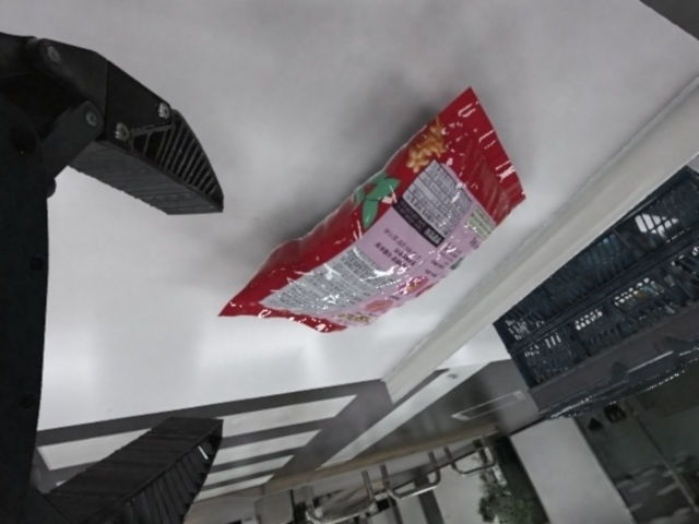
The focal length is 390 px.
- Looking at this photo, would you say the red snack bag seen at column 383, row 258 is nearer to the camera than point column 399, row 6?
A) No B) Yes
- A
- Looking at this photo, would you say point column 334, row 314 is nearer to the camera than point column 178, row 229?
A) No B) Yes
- A
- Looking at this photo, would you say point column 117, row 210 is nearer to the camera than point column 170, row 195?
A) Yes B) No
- B
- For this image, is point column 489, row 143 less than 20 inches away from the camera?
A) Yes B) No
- A
